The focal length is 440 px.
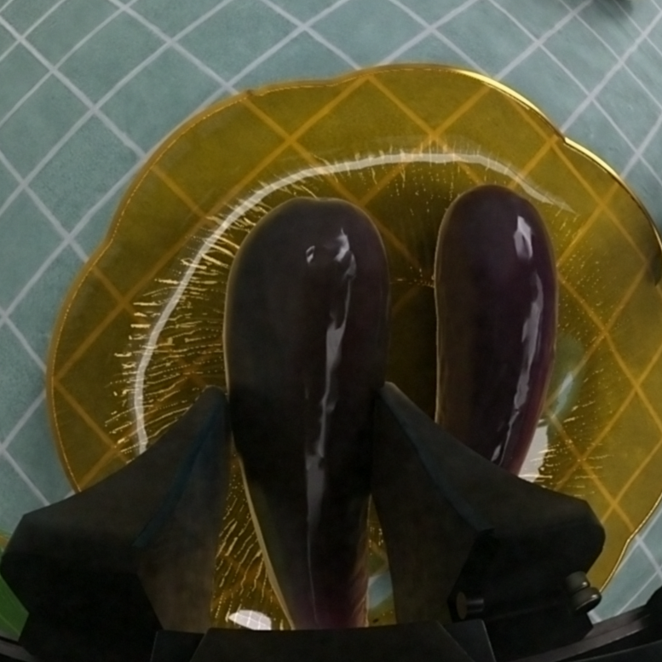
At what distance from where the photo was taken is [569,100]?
0.181 meters

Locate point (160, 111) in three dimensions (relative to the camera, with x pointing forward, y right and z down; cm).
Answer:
(16.4, -7.2, -9.6)

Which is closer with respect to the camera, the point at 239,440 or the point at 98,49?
the point at 239,440

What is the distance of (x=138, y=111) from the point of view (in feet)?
0.534

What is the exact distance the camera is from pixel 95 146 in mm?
161

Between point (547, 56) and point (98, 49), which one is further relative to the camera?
point (547, 56)

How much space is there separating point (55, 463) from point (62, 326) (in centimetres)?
7.6

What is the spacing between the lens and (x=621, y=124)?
18.5 centimetres

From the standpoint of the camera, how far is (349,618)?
107 millimetres

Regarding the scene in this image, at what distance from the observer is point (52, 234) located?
0.524ft

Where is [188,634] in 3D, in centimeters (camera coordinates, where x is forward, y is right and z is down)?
(3.3, -1.3, 2.9)

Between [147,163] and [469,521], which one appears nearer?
[469,521]

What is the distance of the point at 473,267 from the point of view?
0.442 feet

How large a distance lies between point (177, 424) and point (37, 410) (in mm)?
117

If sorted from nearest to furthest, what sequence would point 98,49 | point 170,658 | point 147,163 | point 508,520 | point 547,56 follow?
point 170,658
point 508,520
point 147,163
point 98,49
point 547,56

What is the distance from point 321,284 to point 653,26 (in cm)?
31.0

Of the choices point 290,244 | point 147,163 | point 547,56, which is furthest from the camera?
point 547,56

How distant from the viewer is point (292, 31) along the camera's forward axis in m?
0.169

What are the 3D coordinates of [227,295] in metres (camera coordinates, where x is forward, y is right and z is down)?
(0.108, -0.026, -0.009)

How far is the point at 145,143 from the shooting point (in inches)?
6.44

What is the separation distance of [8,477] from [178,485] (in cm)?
15.8

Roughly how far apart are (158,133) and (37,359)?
4.36 inches

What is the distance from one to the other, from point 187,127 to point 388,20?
12.1 cm
